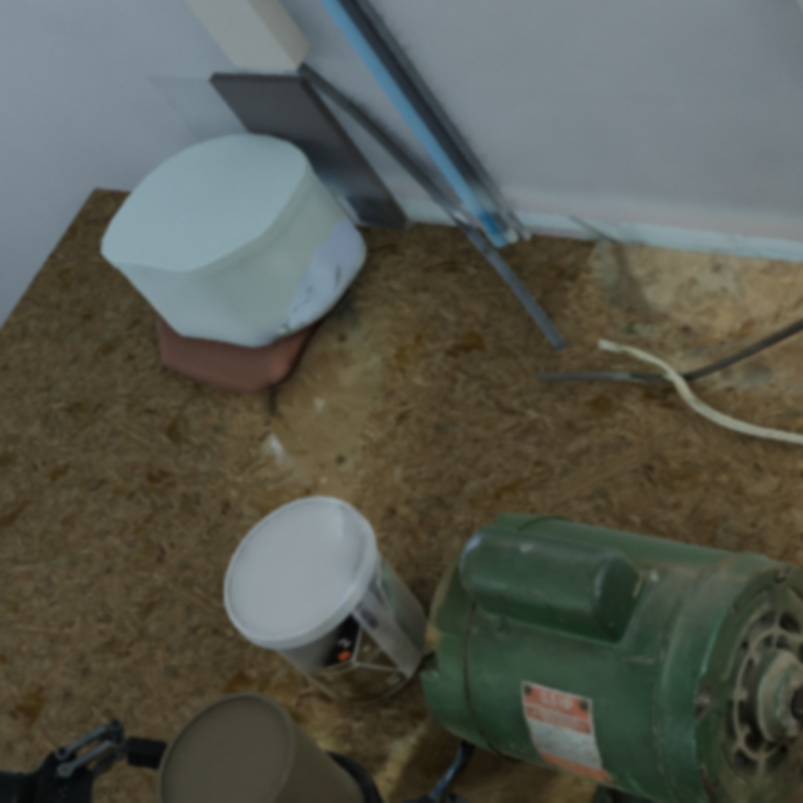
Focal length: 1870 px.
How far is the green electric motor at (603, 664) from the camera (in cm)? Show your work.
True span ≈ 23.6 cm
Endpoints: (427, 632), (785, 697)
Apparent span = √((785 - 427)² + (697 - 632)²) = 364 px
Distance from the camera = focal length · true span / apparent span = 1870 · 23.6 / 364 = 121.2 cm
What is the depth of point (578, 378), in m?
1.504
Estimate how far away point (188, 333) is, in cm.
184.0
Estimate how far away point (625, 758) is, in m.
1.165
